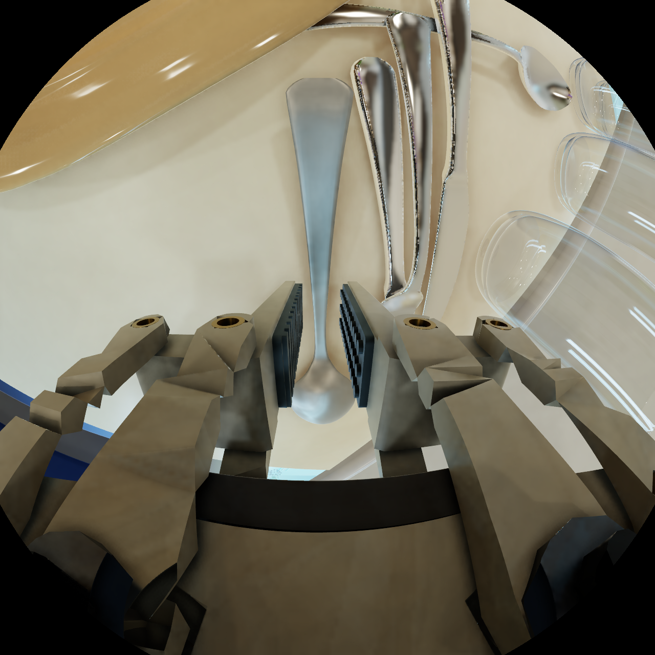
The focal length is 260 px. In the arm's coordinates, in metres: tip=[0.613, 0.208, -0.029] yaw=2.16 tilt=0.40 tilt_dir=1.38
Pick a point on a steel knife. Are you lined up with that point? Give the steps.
Steel knife: pixel (455, 192)
Going straight down, the gripper lands at: (314, 295)
Gap right in the picture ≈ 0.066 m
Gap up in the picture ≈ 0.048 m
Picture right, in the arm's axes = (cos(yaw), sin(yaw)) = (cos(2.16), sin(2.16)) = (-0.556, 0.831)
Picture up, in the arm's axes = (-sin(yaw), cos(yaw)) = (-0.831, -0.556)
Move = gap right * picture right + gap up * picture up = 0.066 * (-0.556, 0.831) + 0.048 * (-0.831, -0.556) = (-0.077, 0.028) m
New position = tip + move = (0.613, 0.208) + (-0.077, 0.028) = (0.536, 0.236) m
Length of the move = sqrt((-0.077)^2 + 0.028^2) = 0.082 m
Lined up (within 0.02 m)? 0.082 >= 0.02, so no
